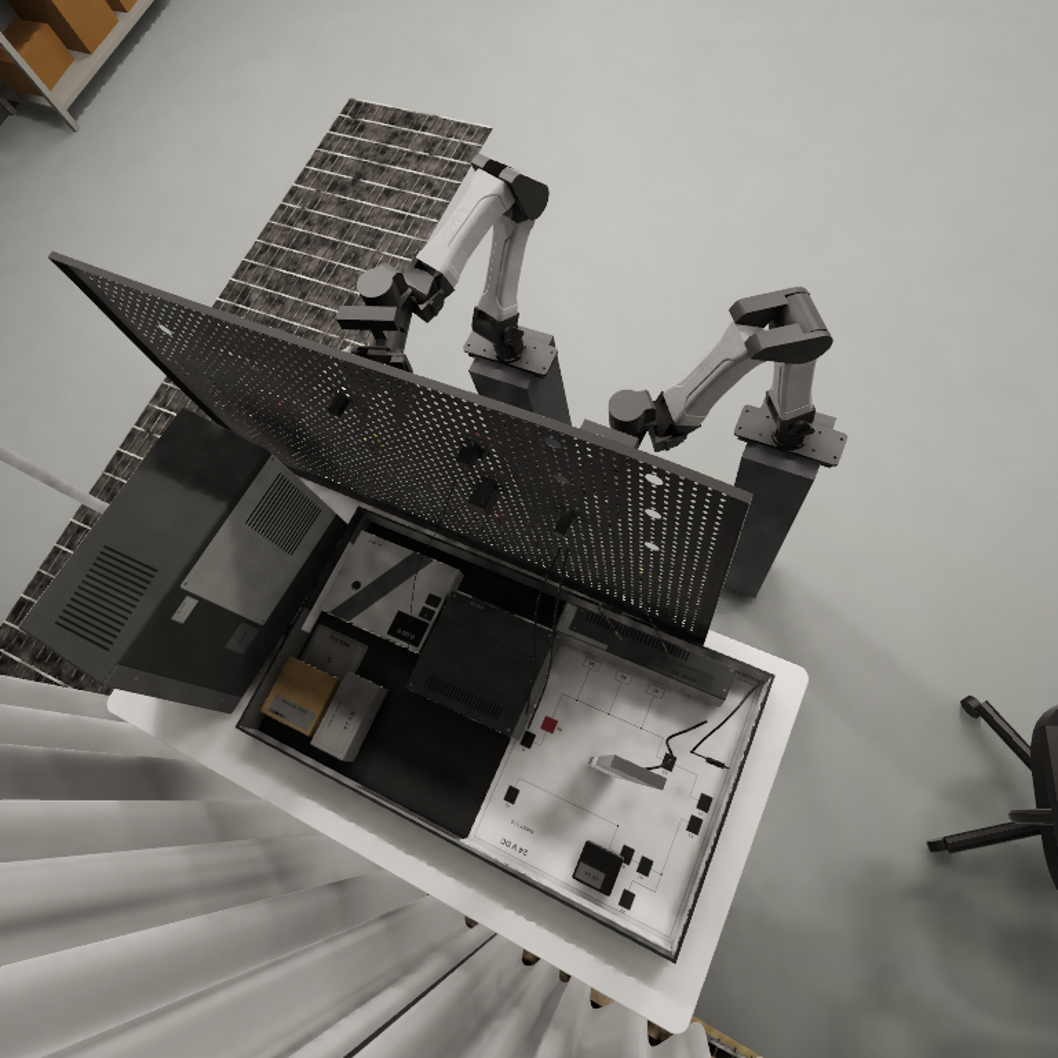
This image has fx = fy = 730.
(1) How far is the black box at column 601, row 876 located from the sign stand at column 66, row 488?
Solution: 1.20 m.
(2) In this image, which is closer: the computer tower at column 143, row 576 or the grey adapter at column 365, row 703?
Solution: The computer tower.
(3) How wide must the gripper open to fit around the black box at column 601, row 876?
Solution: 0.07 m.
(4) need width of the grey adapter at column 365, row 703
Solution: 0.08 m.
